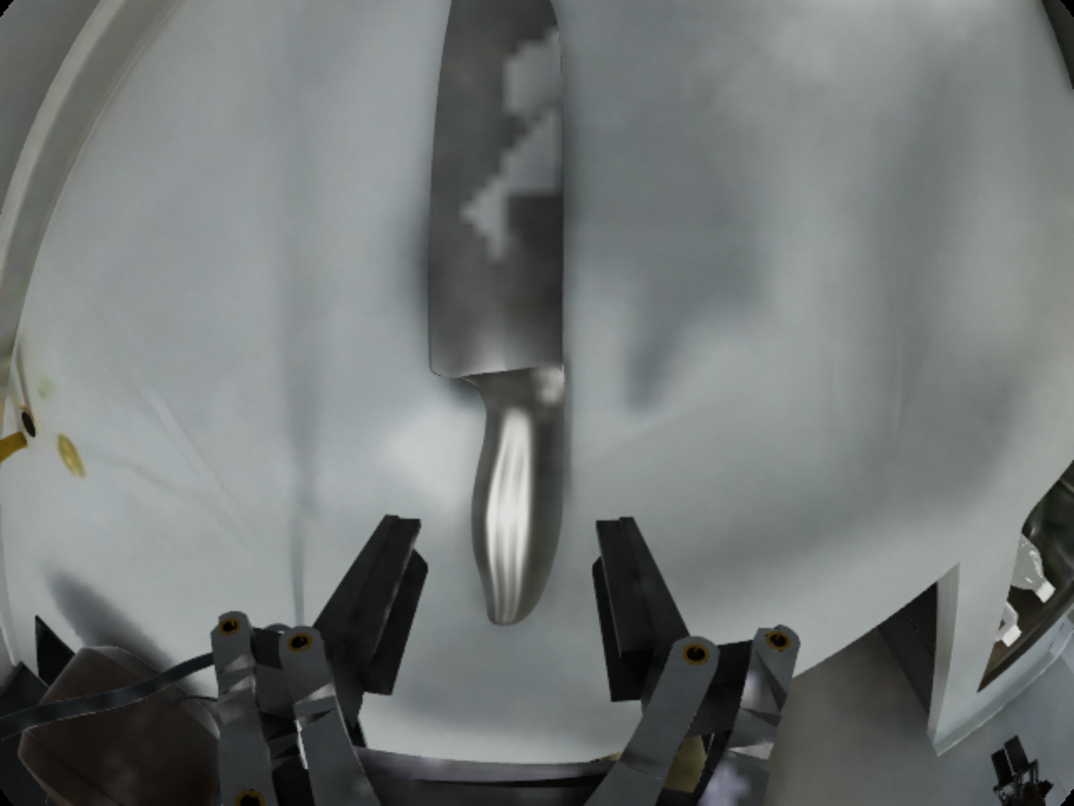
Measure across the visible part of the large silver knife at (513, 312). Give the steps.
Real span ~ 4.9 cm
Opposite edges: (428, 313), (563, 312)
Span in pixels = sqrt((563 - 428)**2 + (313 - 312)**2) = 135 px
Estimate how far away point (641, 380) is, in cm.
17.8
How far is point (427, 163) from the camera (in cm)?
14.4
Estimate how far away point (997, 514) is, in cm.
22.3
